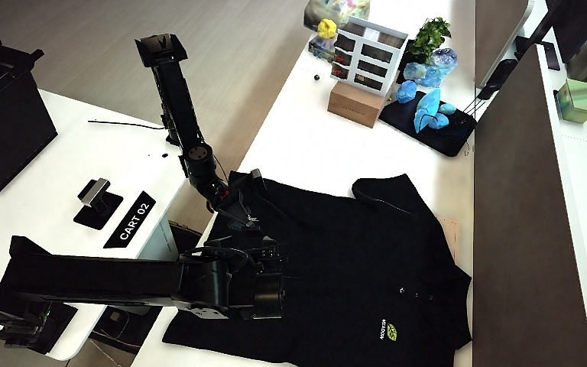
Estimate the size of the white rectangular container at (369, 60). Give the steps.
Actual span ≈ 21.3 cm
Edge pixels: (336, 43), (398, 66)
Span in the image = sqrt((398 - 336)^2 + (66 - 43)^2) = 66 px
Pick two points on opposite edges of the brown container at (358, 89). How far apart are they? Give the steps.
Actual span ≈ 17.9 cm
Edge pixels: (338, 81), (386, 100)
Span in the image = sqrt((386 - 338)^2 + (100 - 81)^2) = 52 px
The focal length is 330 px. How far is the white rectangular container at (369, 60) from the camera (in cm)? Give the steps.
Depth = focal length * actual span / span in the image = 330 * 21.3 / 66 = 106.5 cm
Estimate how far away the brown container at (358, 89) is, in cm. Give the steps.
Depth = focal length * actual span / span in the image = 330 * 17.9 / 52 = 113.6 cm
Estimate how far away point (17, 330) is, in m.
0.561
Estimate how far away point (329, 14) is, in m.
1.375
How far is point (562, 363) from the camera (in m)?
0.484
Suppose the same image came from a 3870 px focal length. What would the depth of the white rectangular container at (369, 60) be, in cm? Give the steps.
Depth = focal length * actual span / span in the image = 3870 * 21.3 / 66 = 1249.0 cm
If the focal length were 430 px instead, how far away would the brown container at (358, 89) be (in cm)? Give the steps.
Depth = focal length * actual span / span in the image = 430 * 17.9 / 52 = 148.0 cm
